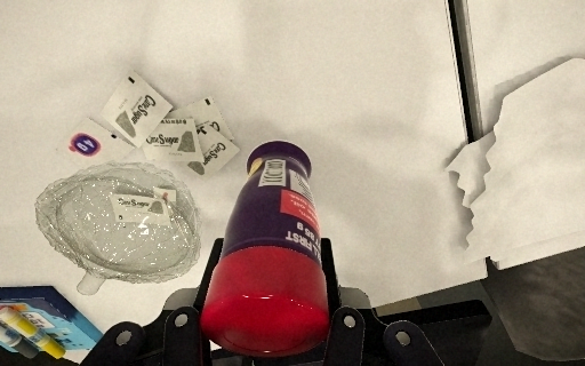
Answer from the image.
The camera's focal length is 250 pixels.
Input: Distance of the sweetener packet at column 123, row 109 from the lens (cm)?
Output: Roughly 20.6 centimetres from the viewpoint.
Input: What's the range from the camera to the clear round glassware at column 67, row 217 (cm)?
Output: About 18.7 centimetres from the camera.
Input: Now find how far the spot at pixel column 349, row 26 is from the sweetener packet at column 123, row 109. In cm, please.
Output: About 18.6 centimetres apart.
Input: How much more remote from the camera is the spot at pixel column 482, row 254 than the clear glass bowl at column 154, row 180 (cm)?
Output: Depth difference is 9.3 centimetres.
Input: How far back from the lens is the spot at pixel column 6, row 172 (cm)?
Output: It's roughly 24.5 centimetres from the lens.
Input: Of the two, the spot at pixel column 22, row 341 and the spot at pixel column 337, row 68, which is closest to the camera?
Output: The spot at pixel column 337, row 68 is closer to the camera.
Input: Depth check: is the spot at pixel column 465, row 203 in front of the spot at pixel column 121, row 100 from the camera's point of view?
Output: nope
Input: Given 40 centimetres, is the spot at pixel column 349, row 26 nearer the camera than that?
Output: yep
